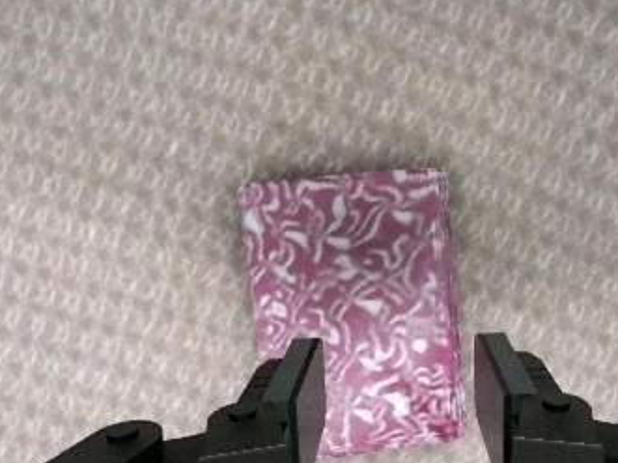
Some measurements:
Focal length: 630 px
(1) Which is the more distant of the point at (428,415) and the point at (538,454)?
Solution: The point at (428,415).
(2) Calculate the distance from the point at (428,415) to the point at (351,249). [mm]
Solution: 58mm.
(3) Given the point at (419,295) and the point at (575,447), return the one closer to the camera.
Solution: The point at (575,447).
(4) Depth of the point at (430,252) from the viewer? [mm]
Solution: 183mm.
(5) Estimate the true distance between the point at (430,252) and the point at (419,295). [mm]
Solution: 14mm.
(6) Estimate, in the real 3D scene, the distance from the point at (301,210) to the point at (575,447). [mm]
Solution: 116mm.
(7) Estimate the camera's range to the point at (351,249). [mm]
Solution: 186mm.
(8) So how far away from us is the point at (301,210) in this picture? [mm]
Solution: 185mm.
